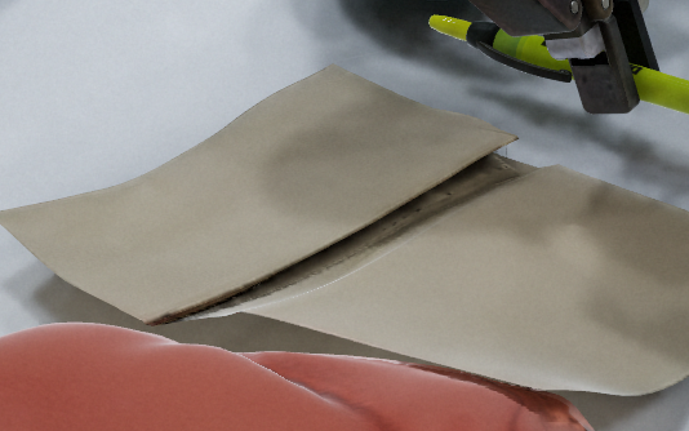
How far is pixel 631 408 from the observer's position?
13.58 inches

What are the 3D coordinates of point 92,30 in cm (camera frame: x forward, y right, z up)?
(57.7, -12.3, 9.0)

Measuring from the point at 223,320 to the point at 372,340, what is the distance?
0.329 feet

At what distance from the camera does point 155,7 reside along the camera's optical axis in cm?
59.0

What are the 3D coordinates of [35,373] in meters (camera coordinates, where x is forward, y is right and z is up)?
(0.249, -0.064, -0.033)

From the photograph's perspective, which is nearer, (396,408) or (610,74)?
(396,408)

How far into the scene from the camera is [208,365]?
0.826 ft

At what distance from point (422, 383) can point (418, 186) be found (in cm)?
14.9

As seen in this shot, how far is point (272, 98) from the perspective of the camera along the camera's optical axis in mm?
483

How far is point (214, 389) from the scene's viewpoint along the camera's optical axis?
243 mm

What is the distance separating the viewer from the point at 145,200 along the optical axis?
43.9 cm

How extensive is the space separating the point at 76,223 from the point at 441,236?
0.426 ft

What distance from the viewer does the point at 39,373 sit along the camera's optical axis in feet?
0.816

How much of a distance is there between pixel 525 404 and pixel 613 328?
0.088m

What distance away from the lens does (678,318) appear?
36.4 centimetres

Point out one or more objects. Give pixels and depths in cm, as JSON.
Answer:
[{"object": "brown paper", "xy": [336, 173], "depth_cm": 42.8}]

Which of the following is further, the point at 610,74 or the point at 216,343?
the point at 610,74

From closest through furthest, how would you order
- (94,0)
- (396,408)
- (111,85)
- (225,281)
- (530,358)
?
(396,408)
(530,358)
(225,281)
(111,85)
(94,0)
